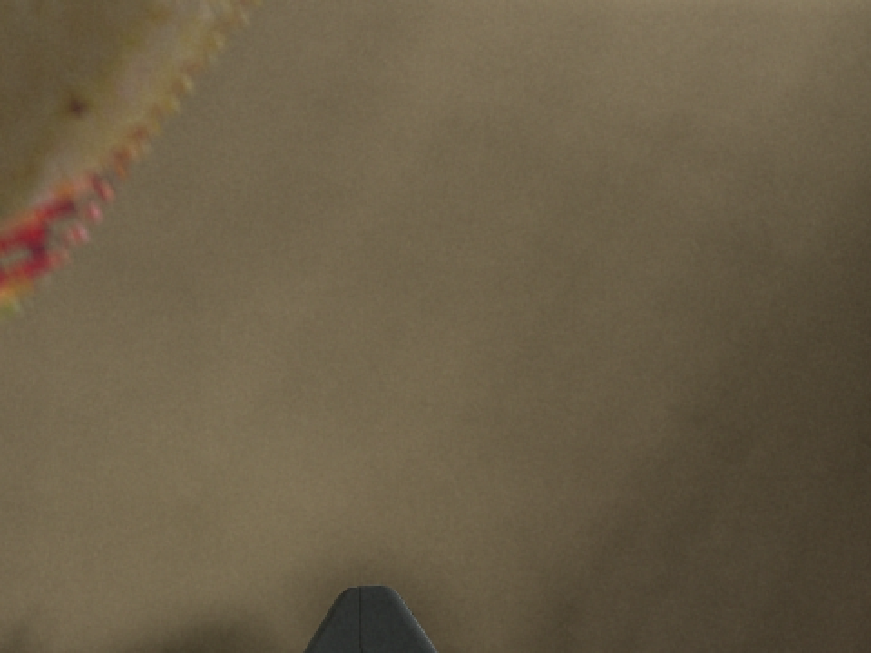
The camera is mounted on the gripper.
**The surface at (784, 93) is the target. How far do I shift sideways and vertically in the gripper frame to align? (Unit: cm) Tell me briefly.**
It's 4.0 centimeters right and 3.9 centimeters up.

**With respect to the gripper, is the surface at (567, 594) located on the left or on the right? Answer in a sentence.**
To line up with the surface at (567, 594), the gripper must shift right.

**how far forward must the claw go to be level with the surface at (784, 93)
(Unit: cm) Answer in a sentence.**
Only counting the approach direction, the surface at (784, 93) is forward of the fingertip plane by 3.2 centimeters.

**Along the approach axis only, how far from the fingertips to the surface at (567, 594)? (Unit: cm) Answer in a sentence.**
Counting only the direction the gripper points, the surface at (567, 594) is ahead of the jaw tips by 1.2 centimeters.

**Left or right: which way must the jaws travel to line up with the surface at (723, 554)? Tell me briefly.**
The surface at (723, 554) is positioned to the gripper's right.

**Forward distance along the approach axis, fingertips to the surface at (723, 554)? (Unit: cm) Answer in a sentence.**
The along-axis distance from the fingertips to the surface at (723, 554) works out to 1.3 centimeters.

